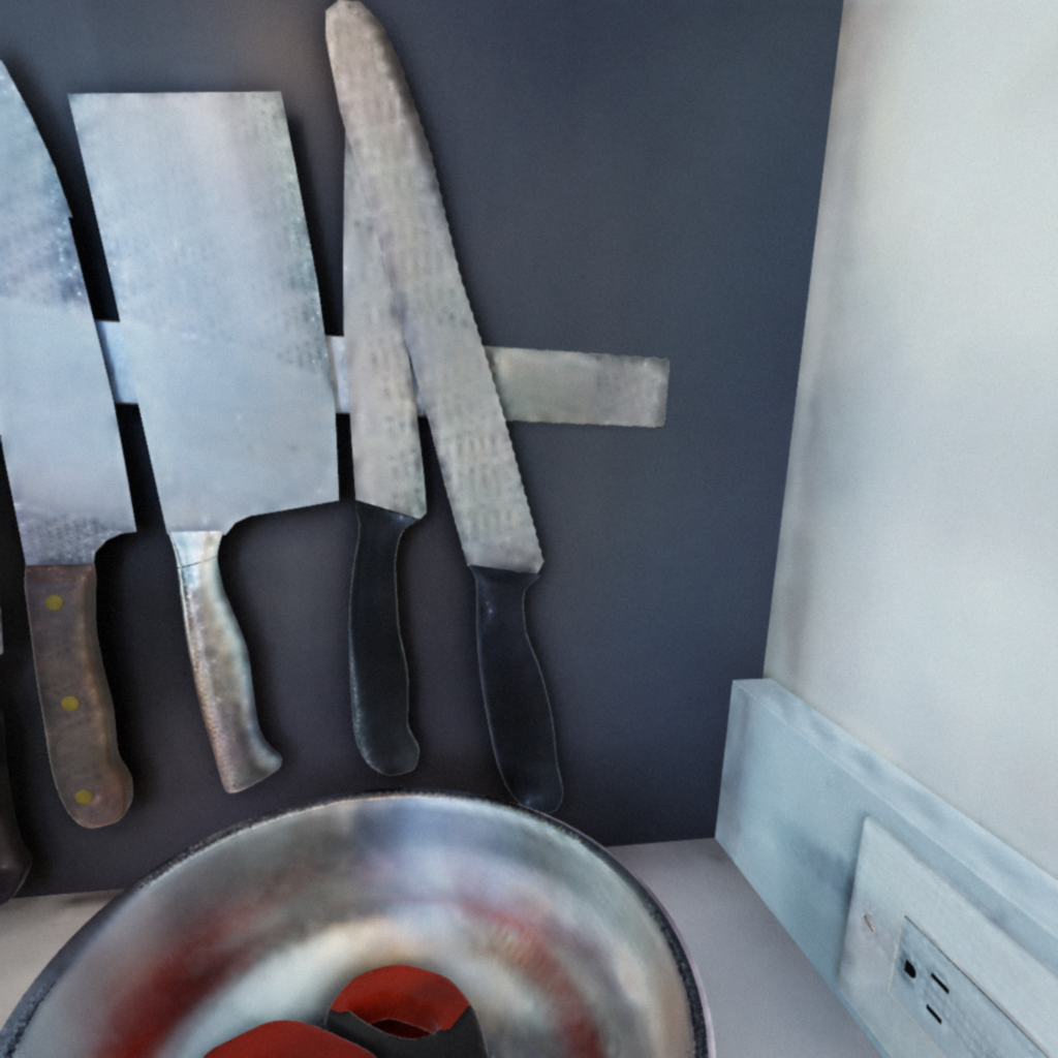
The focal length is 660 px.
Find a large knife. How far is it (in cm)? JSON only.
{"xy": [49, 314], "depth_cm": 26.2}
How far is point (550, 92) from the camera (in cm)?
30.0
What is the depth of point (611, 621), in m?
0.35
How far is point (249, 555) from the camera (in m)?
0.31
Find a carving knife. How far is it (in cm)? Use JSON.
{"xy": [391, 382], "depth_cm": 29.6}
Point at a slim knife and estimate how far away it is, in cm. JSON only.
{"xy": [488, 493], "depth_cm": 31.3}
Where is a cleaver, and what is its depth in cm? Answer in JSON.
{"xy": [158, 179], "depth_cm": 26.1}
